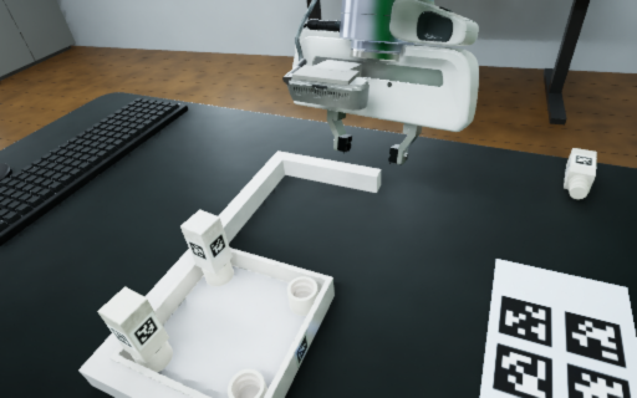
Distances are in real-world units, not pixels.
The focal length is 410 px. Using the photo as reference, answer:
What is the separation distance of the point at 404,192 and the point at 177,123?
488mm

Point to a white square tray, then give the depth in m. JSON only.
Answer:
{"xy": [237, 312], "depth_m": 0.441}

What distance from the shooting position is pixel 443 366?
1.258 feet

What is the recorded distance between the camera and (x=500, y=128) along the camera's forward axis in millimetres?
2078

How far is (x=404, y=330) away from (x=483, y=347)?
7.5cm

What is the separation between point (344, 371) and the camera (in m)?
0.388

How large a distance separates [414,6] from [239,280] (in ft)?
1.113

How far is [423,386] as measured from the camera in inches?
14.59

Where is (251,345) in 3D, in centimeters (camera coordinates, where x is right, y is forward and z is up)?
(-6.7, 40.9, -14.7)

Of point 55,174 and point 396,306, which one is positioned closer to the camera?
point 396,306

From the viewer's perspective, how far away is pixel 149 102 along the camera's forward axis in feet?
2.795

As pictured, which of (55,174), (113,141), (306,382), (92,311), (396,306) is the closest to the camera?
(306,382)

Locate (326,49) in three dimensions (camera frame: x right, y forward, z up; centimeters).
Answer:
(0.8, 42.6, 15.7)

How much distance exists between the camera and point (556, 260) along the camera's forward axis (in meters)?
0.469

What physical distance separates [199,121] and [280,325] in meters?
0.524

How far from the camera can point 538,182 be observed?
0.581 metres

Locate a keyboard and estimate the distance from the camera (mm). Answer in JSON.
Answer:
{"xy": [77, 168], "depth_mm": 682}

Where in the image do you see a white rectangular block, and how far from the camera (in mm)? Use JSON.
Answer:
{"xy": [205, 239], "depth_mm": 423}

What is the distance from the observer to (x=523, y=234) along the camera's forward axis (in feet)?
1.656

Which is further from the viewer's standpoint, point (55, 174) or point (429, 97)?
point (55, 174)
